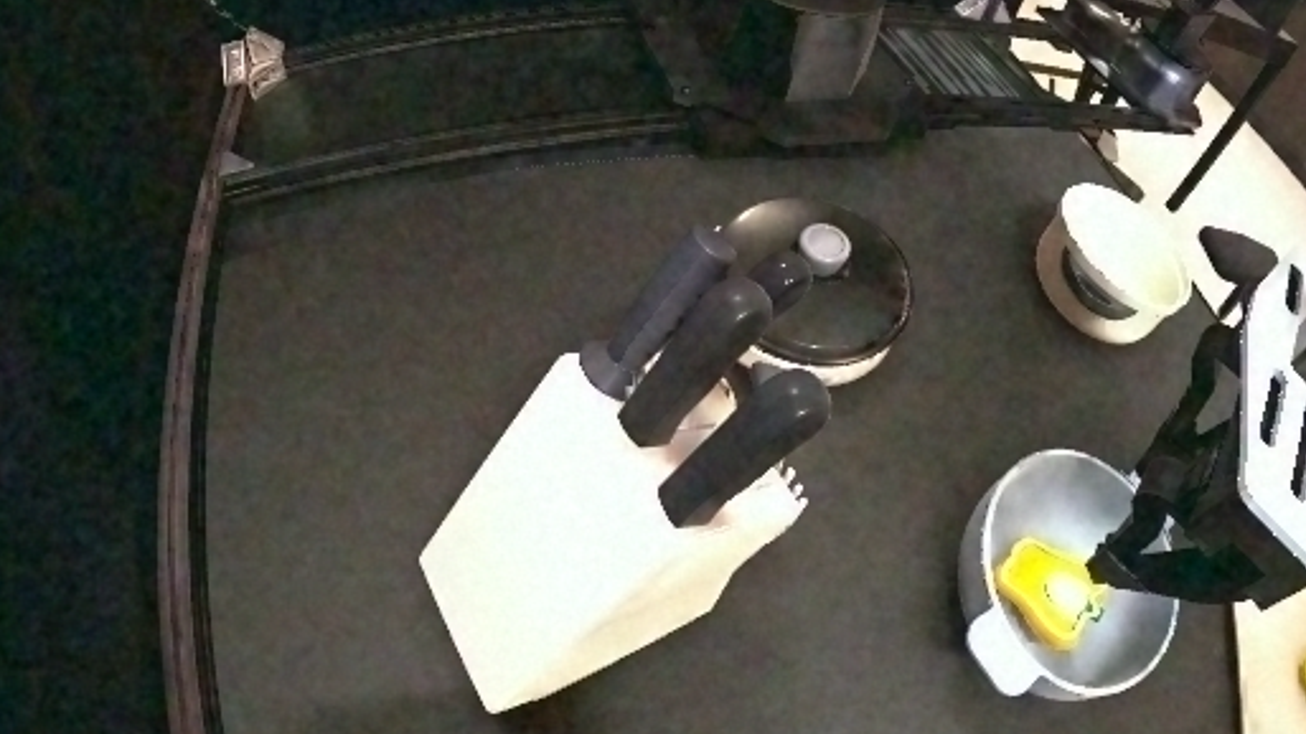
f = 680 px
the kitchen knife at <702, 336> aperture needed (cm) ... 1.7
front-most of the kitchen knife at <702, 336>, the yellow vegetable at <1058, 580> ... kitchen knife
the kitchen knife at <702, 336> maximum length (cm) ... 5.5
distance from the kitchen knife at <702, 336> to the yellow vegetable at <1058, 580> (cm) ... 24.3
